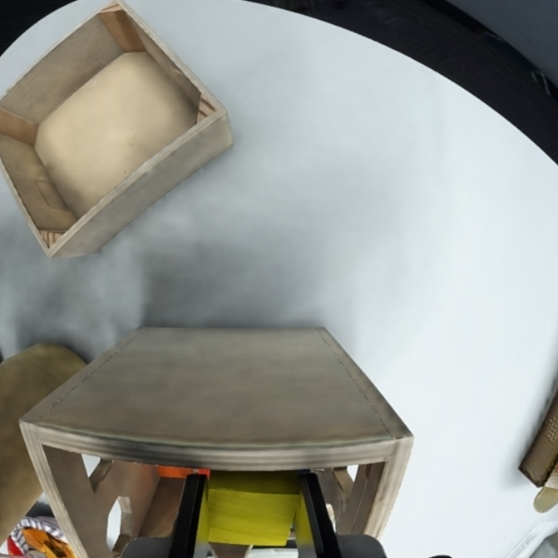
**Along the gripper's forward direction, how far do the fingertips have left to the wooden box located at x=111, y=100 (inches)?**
5

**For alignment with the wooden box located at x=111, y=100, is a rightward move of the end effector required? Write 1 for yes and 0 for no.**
0

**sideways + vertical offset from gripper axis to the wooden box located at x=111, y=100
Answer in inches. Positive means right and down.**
-4, -8

